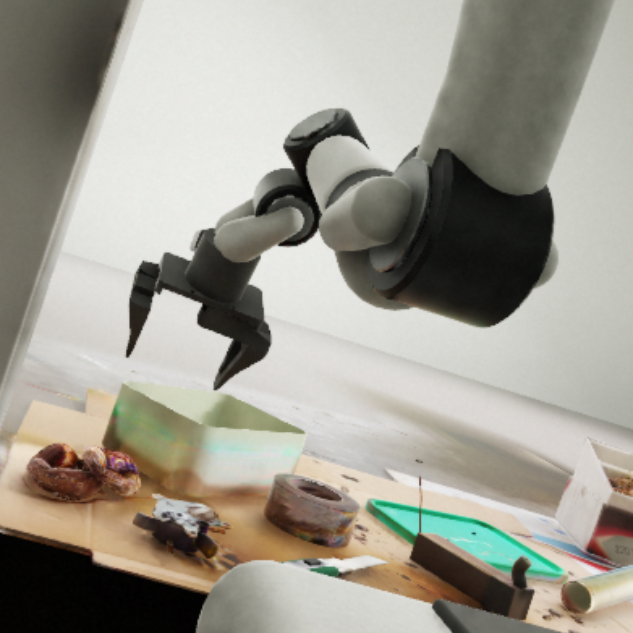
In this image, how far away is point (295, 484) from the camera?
0.837m

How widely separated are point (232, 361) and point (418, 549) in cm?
24.9

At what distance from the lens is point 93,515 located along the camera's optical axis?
2.137ft

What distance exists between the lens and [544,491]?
1.562 meters

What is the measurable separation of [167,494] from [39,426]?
165 mm

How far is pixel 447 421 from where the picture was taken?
6.932 ft

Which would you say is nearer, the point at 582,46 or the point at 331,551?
the point at 582,46

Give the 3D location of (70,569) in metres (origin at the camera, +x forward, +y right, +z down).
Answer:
(0.585, -0.172, 0.175)

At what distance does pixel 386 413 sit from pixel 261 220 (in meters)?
1.218

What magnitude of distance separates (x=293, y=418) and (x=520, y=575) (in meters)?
0.683

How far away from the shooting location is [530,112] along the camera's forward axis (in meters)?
0.416

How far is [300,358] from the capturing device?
2440 mm

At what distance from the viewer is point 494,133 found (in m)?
0.417

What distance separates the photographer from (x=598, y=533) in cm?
115.2

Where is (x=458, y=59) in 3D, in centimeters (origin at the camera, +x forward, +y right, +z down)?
(43.1, 7.2, -13.2)
